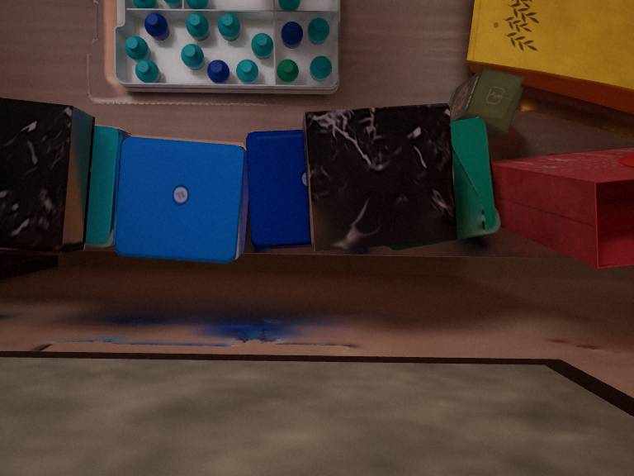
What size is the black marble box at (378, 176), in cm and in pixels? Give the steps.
Actual span: about 13.5 cm
Edge pixels: (306, 181), (453, 172)
Span in pixels = sqrt((453 - 306)^2 + (181 - 172)^2) = 147 px
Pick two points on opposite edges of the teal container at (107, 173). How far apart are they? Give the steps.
Actual span: about 11.9 cm
Edge pixels: (104, 247), (113, 126)
Span in pixels = sqrt((113 - 104)^2 + (247 - 126)^2) = 121 px
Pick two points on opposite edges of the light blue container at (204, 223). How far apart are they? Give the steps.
Actual span: about 13.4 cm
Edge pixels: (118, 195), (247, 204)
Span in pixels = sqrt((247 - 118)^2 + (204 - 195)^2) = 129 px
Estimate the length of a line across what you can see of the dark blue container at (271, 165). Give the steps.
Actual span: about 11.8 cm
Edge pixels: (275, 130), (281, 248)
Span in pixels = sqrt((281 - 275)^2 + (248 - 130)^2) = 118 px
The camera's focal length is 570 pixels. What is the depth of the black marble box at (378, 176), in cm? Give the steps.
Distance = focal length * actual span / span in pixels = 570 * 13.5 / 147 = 52.3 cm
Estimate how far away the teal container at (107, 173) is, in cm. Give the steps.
Distance = focal length * actual span / span in pixels = 570 * 11.9 / 121 = 56.1 cm
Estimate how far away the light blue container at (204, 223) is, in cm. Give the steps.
Distance = focal length * actual span / span in pixels = 570 * 13.4 / 129 = 59.2 cm
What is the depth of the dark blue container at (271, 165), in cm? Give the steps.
Distance = focal length * actual span / span in pixels = 570 * 11.8 / 118 = 57.0 cm
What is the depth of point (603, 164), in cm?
55.9
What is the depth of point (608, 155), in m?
0.642
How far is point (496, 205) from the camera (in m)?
0.589
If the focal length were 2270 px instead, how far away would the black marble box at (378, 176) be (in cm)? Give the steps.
Distance = focal length * actual span / span in pixels = 2270 * 13.5 / 147 = 208.5 cm
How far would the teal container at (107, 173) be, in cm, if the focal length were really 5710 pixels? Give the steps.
Distance = focal length * actual span / span in pixels = 5710 * 11.9 / 121 = 561.6 cm
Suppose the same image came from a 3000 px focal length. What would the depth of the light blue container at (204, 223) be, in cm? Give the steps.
Distance = focal length * actual span / span in pixels = 3000 * 13.4 / 129 = 311.6 cm
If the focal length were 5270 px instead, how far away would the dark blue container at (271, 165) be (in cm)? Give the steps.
Distance = focal length * actual span / span in pixels = 5270 * 11.8 / 118 = 527.0 cm
